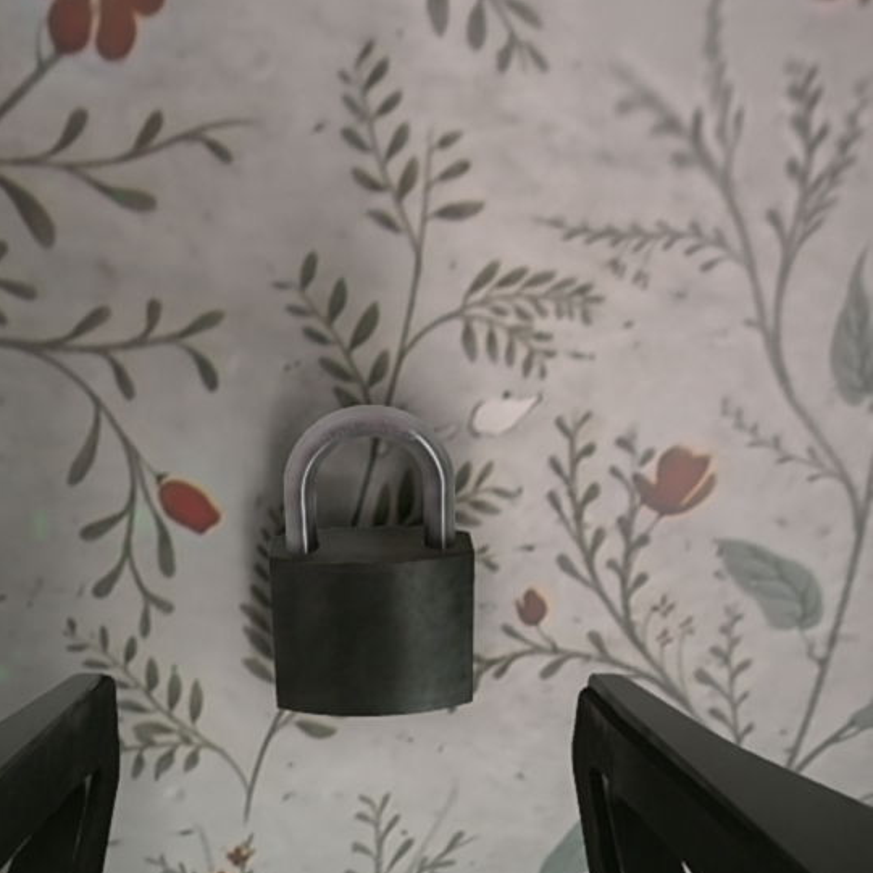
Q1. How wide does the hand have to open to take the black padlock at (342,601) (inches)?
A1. ~1.3 inches

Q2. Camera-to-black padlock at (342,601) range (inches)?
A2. ~6.5 inches

